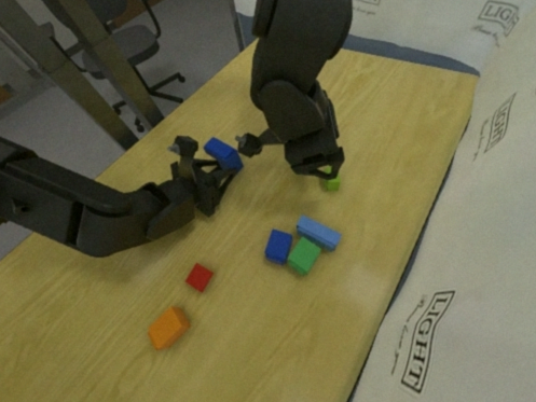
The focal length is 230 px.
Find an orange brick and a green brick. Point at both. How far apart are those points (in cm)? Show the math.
Orange brick: at (178, 326), depth ≈ 31.6 cm
Green brick: at (311, 253), depth ≈ 33.7 cm
Gap in the image plane ≈ 20.5 cm
Depth gap = 33.7 - 31.6 = 2.1 cm
Total distance = sqrt(gap in the image plane^2 + depth gap^2) = sqrt(20.5^2 + 2.1^2) = 20.6 cm
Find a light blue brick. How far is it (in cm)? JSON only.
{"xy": [320, 238], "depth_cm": 34.8}
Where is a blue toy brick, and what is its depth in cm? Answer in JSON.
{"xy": [229, 153], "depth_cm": 42.8}
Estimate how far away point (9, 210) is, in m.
0.289
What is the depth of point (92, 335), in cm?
35.7
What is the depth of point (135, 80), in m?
0.565
